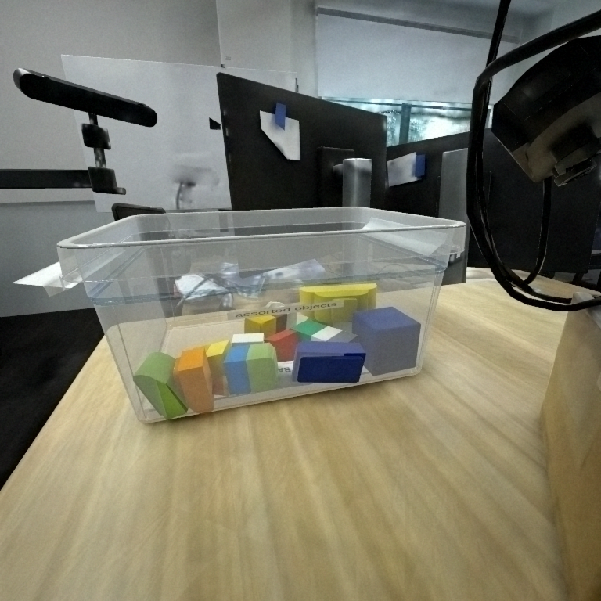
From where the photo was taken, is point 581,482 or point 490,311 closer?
point 581,482

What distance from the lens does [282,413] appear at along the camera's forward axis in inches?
10.60

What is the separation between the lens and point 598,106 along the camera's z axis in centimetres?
11.8

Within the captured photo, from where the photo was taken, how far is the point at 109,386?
310 millimetres

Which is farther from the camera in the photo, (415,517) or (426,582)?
(415,517)

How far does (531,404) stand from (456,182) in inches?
23.27

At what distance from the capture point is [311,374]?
0.278 meters

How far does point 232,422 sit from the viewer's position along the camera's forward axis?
0.854 feet

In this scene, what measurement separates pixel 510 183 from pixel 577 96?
762mm

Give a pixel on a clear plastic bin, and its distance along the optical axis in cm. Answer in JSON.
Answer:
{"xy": [159, 293], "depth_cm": 21.7}

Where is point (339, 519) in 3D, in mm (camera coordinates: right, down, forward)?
(23, 128, 184)

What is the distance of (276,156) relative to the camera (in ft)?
1.916

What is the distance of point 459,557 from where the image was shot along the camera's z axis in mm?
164

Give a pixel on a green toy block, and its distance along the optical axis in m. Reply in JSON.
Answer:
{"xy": [167, 399], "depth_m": 0.250}

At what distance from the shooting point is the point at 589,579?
132 mm

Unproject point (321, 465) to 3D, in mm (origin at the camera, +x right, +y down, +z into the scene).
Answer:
(15, 115, 219)

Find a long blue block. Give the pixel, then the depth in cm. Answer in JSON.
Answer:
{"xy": [319, 372], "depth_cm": 27.8}

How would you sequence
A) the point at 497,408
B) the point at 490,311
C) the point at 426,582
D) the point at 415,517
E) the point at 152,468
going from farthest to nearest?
the point at 490,311
the point at 497,408
the point at 152,468
the point at 415,517
the point at 426,582

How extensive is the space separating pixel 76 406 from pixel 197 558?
19.2 centimetres

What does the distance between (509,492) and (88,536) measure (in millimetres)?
253
